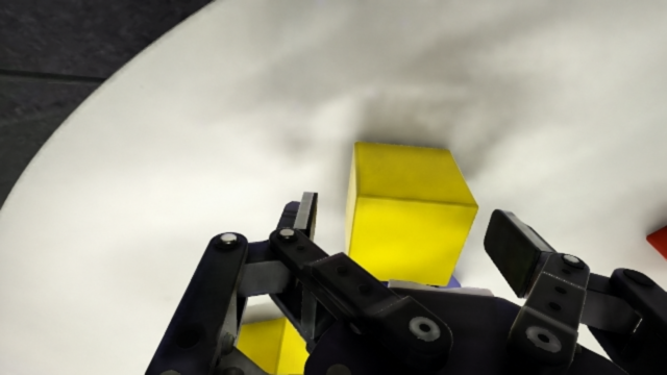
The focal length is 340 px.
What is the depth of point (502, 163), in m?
0.177
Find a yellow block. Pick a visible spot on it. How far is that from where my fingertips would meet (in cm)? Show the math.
Where the fingertips would meet: pixel (398, 206), depth ≈ 17.3 cm
Yellow block: pixel (386, 222), depth ≈ 14.0 cm
Ahead = object depth - fingertip depth = 14.0 - 17.3 = -3.3 cm
Right of the fingertips ≈ -1.1 cm
Down from the fingertips ≈ 0.5 cm
Straight-line distance = √(ahead² + right² + down²) = √((-3.3)² + (-1.1)² + 0.5²) = 3.5 cm
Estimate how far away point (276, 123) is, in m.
0.170
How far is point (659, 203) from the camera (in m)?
0.187
